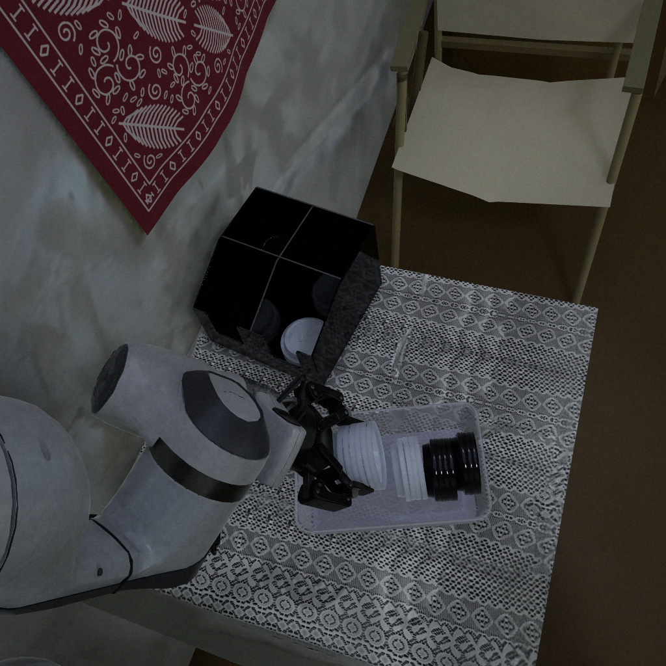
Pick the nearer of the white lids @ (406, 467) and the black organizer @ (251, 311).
white lids
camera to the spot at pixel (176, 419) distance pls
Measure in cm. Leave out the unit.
55.7
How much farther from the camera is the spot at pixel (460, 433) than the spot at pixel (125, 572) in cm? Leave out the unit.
35.6
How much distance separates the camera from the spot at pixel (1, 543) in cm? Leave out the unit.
32.9
